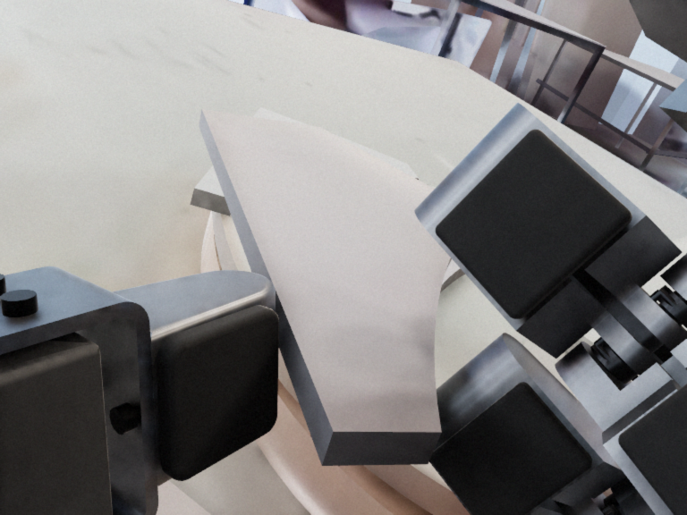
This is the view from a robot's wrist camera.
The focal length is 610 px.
Q1. Along the viewing direction, how far away is the spot at (607,196)? Measure in inches. Roughly is fine.
A1. Approx. 3 in.

Q2. Along the viewing direction, how far away is the flat grey offcut at (348,213)? Measure in inches. Roughly is fine.
A2. Approx. 6 in.

Q3. Along the viewing direction, how far away is the spot at (26,471)? Measure in inches. Roughly is fine.
A3. Approx. 3 in.

